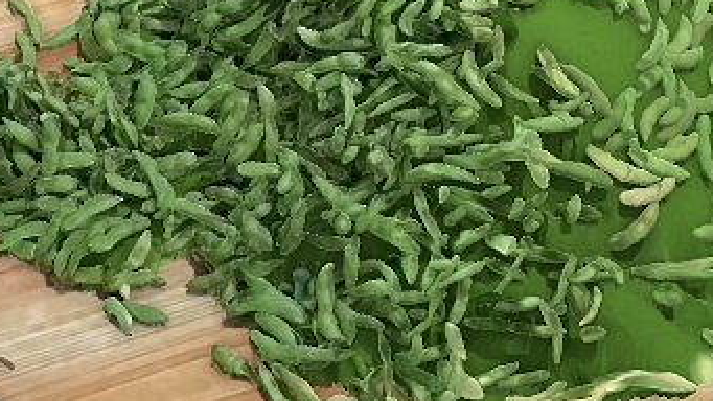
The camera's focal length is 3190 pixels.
How far back from the lens is pixel x=289, y=207? [feet] Round it.
7 ft
Range to pixel x=51, y=76? [feet] Round it.
7 ft
Need depth of pixel x=208, y=253 from the camera. [feet] Round it.
7 ft
how far away is pixel x=433, y=90 from the camera in this shot
[feet] Round it.
7 ft
Guess how far pixel x=613, y=26 is from the lens. [feet] Round it.
7 ft
Estimate the distance between the camera and pixel x=427, y=186. [feet] Round it.
7 ft
depth of pixel x=481, y=59
[feet] Round it.
7 ft
